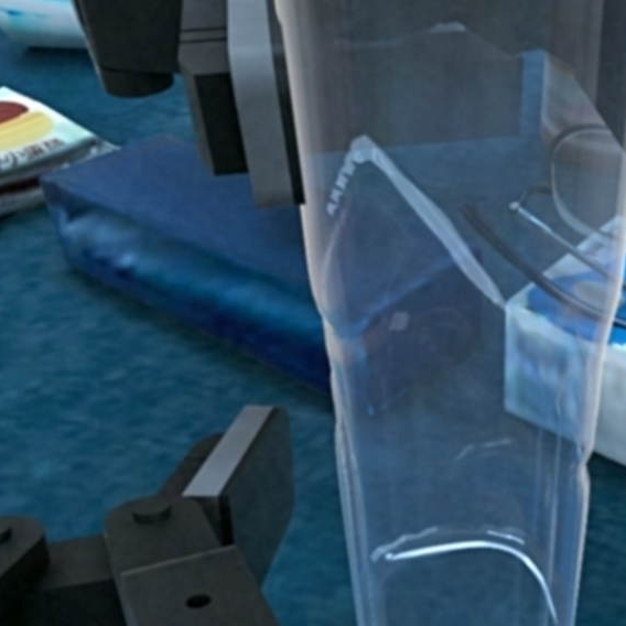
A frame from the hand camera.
The blue box at column 241, row 314 appears at a camera distance of 27.7 cm.
Measured from the camera, the surface at column 196, row 211 is 29.8 cm away.
From the camera's viewpoint, the closer of the surface at column 107, row 237 and the surface at column 316, row 359 is the surface at column 316, row 359.
In this image, the depth of the surface at column 255, row 209 is roughly 29.5 cm.
Between the surface at column 8, row 373 and the surface at column 4, row 201, the one more in the foreground is the surface at column 8, row 373.
From the viewpoint of this photo, the surface at column 121, row 225 is 30.5 cm away.
